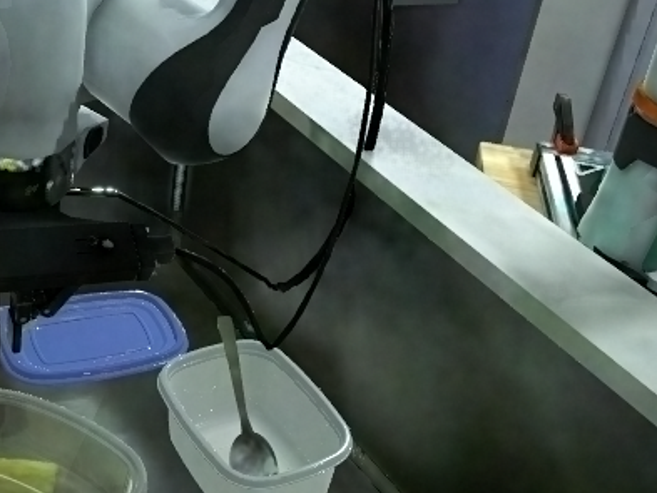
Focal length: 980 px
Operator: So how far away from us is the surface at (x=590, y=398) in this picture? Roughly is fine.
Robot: 58 cm
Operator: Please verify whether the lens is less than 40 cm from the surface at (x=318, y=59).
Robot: No
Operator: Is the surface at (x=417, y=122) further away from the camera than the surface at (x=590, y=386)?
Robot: Yes
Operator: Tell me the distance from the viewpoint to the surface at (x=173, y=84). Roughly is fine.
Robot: 64 cm
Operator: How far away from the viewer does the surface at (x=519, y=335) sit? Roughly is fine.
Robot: 62 cm
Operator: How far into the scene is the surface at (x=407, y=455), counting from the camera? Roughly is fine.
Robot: 74 cm
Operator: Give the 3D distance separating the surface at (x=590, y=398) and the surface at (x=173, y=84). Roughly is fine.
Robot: 33 cm
